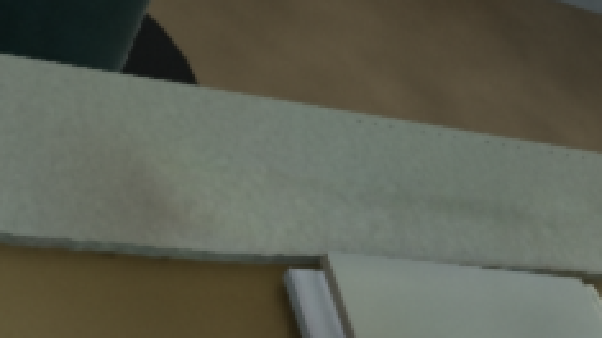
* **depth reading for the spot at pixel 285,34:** 6 ft
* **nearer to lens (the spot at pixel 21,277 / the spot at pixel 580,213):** The spot at pixel 21,277
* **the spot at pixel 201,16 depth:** 6 ft
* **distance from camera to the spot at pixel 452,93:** 7 ft
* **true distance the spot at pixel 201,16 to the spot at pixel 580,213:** 5 ft
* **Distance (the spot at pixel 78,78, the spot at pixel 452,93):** 6 ft
